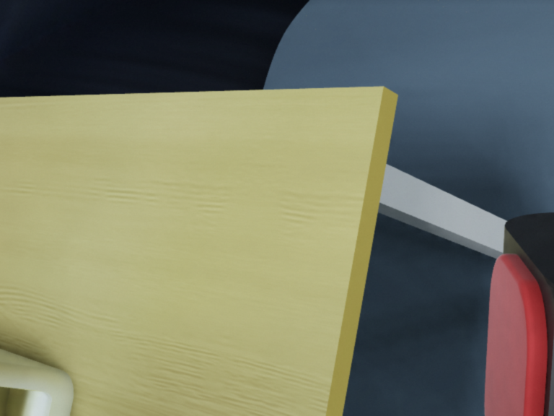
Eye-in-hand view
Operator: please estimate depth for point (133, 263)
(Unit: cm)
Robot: 94.8cm
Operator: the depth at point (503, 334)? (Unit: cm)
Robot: 13.2cm
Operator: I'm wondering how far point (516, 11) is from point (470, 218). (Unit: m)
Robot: 0.671m
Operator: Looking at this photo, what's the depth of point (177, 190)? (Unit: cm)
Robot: 93.0cm
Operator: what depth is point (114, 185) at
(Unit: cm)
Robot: 99.6cm
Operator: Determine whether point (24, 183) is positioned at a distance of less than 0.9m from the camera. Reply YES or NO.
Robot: NO
